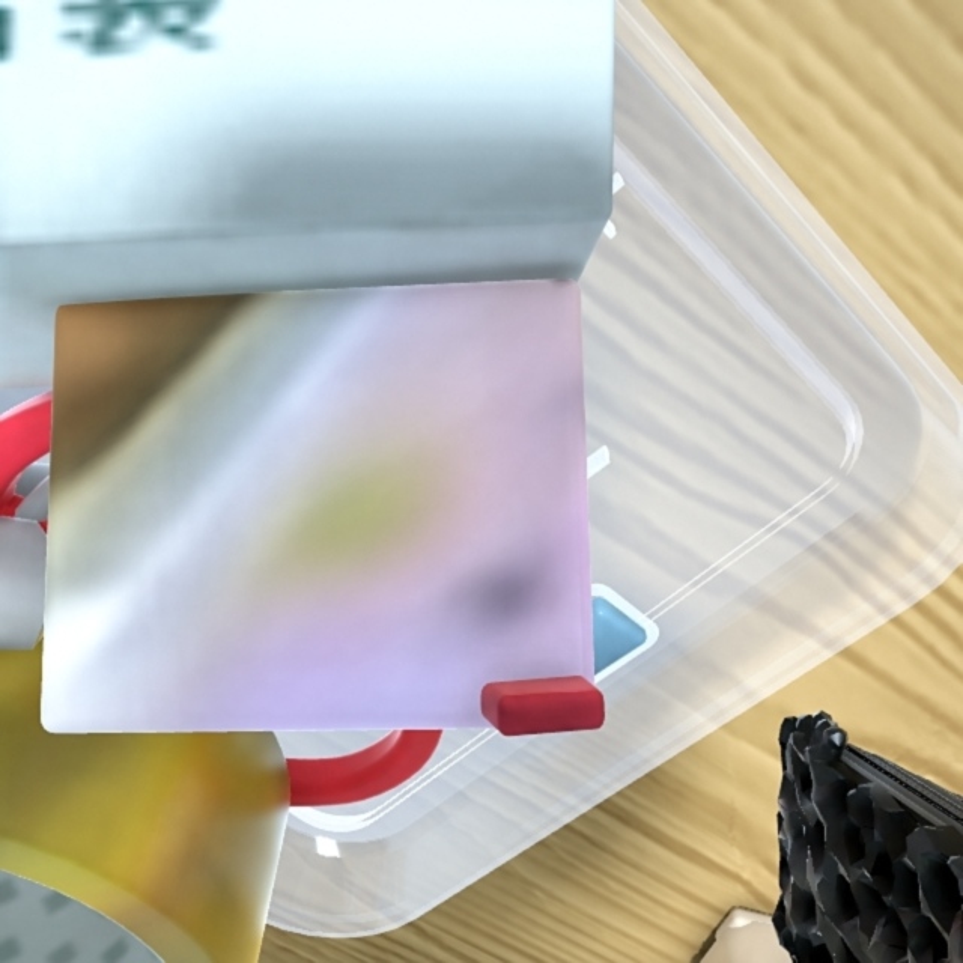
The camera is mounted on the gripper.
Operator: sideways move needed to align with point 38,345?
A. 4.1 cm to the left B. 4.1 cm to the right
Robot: A
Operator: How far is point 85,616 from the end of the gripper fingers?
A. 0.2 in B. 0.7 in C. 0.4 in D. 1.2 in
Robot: D
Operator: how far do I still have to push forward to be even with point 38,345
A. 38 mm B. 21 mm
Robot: A
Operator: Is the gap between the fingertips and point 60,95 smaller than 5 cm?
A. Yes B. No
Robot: B
